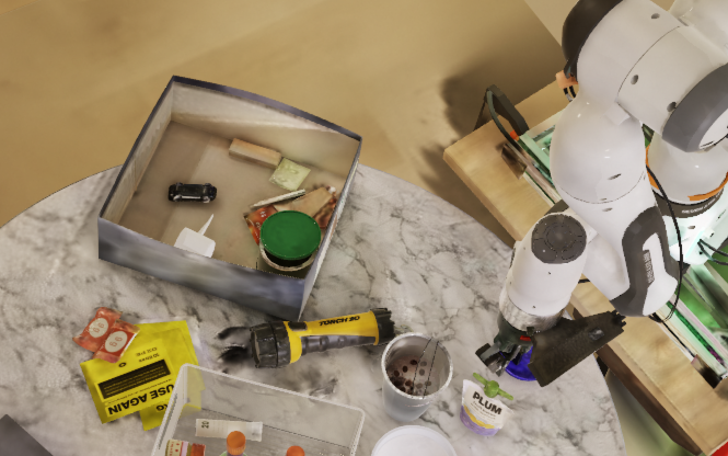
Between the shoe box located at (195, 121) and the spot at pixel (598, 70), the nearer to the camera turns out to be the spot at pixel (598, 70).
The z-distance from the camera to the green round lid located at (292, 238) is 2.24 m.
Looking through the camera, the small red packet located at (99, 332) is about 2.20 m away.
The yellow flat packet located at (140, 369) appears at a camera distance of 2.18 m.
